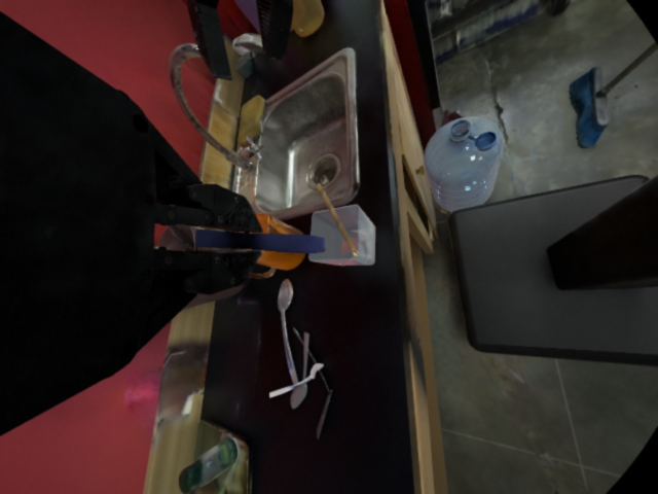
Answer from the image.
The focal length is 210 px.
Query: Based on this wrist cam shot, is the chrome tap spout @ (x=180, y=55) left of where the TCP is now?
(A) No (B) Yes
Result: B
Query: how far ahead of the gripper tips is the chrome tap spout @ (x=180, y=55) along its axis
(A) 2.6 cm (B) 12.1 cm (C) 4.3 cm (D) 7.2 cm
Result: B
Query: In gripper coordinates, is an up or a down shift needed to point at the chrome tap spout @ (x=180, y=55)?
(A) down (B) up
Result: B
